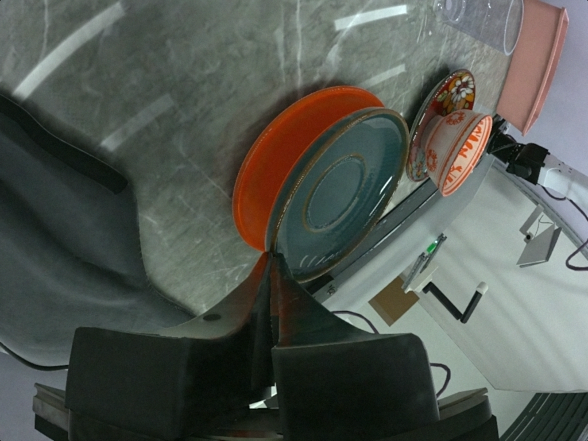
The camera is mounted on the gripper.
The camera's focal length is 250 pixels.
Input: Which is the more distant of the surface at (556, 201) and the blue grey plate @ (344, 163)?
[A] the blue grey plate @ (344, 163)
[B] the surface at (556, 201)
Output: [B] the surface at (556, 201)
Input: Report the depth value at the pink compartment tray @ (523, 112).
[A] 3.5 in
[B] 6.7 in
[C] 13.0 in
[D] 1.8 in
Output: [C] 13.0 in
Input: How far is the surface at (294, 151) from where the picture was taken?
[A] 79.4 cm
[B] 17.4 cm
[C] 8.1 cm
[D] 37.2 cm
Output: [B] 17.4 cm
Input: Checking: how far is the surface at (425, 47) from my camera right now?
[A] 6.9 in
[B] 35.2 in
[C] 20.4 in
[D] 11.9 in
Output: [A] 6.9 in
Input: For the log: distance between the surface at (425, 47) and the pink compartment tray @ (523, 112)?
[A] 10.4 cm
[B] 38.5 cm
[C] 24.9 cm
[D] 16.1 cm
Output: [B] 38.5 cm
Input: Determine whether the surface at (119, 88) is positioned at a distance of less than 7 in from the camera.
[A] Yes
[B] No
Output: [A] Yes
